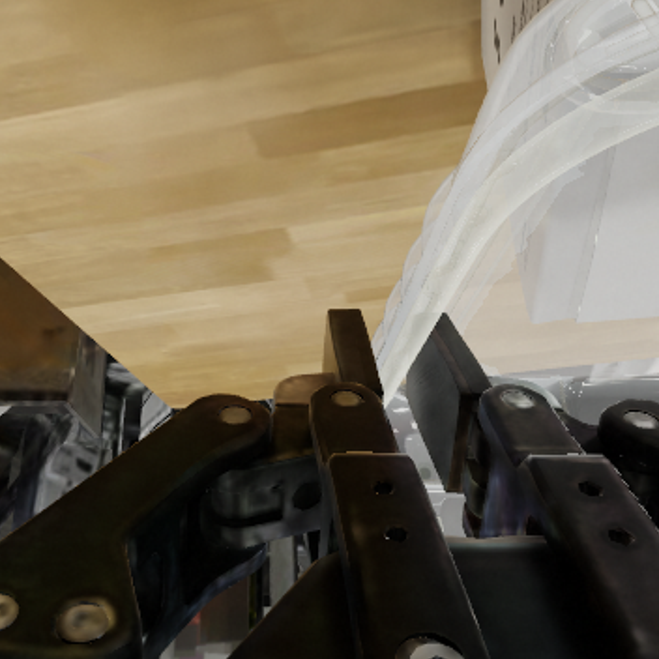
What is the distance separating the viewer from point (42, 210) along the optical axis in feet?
1.20

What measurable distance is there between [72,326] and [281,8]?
1245 millimetres

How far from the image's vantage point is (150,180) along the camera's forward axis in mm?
349

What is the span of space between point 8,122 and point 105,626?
0.903ft

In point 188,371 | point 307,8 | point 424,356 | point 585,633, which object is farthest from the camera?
point 188,371

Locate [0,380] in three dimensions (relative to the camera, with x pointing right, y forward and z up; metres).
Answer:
(-0.591, 1.396, -0.092)

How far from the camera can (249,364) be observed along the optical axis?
54.4 centimetres

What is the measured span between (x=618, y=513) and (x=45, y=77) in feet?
0.86

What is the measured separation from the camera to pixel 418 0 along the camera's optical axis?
264 millimetres

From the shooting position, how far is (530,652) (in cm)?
8.6

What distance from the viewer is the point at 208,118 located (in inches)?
12.33

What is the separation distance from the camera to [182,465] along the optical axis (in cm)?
10.8

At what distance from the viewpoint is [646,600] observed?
86 millimetres

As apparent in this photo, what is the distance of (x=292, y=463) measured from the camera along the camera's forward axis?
12.2 cm

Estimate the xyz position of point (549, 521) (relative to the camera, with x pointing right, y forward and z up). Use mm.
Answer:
(27, 101, -24)

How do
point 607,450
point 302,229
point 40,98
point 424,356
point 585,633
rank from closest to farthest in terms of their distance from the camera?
1. point 585,633
2. point 607,450
3. point 424,356
4. point 40,98
5. point 302,229

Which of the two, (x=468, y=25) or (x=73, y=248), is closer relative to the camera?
(x=468, y=25)

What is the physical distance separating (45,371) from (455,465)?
4.436 feet

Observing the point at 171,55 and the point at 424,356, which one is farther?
the point at 171,55

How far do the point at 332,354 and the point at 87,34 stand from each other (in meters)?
0.18

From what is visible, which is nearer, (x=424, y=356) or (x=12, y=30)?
(x=424, y=356)

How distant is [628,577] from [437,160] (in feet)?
0.90

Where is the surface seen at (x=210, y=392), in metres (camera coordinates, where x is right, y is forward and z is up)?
(-0.089, 0.590, -0.046)
